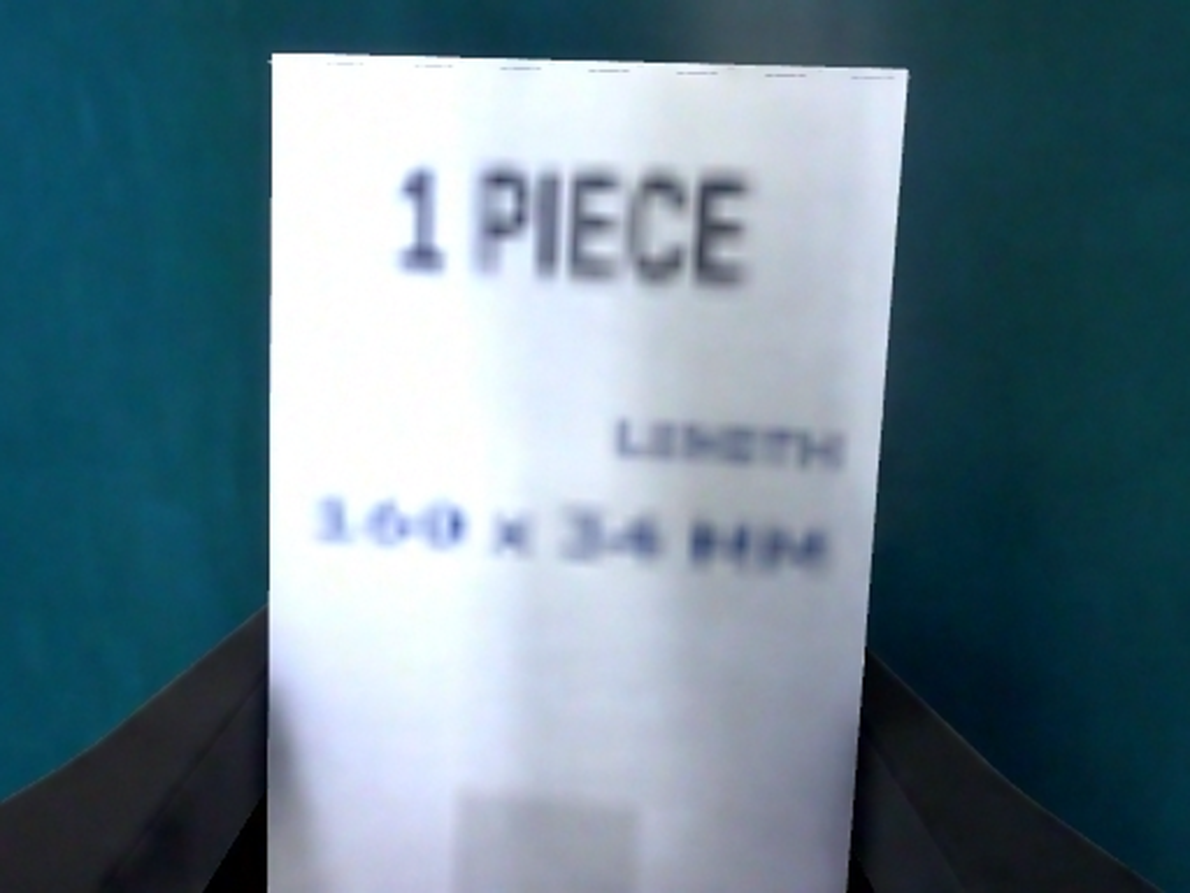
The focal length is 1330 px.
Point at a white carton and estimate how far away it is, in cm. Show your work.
Position in the image: (703, 329)
Opposite edges: (269, 473), (877, 473)
Apparent span = 877 - 269 = 608 px
True span ≈ 4.2 cm
Depth = focal length × true span / apparent span = 1330 × 4.2 / 608 = 9.2 cm
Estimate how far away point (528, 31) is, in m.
0.144
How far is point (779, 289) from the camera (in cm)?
8.6
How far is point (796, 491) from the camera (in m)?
0.088
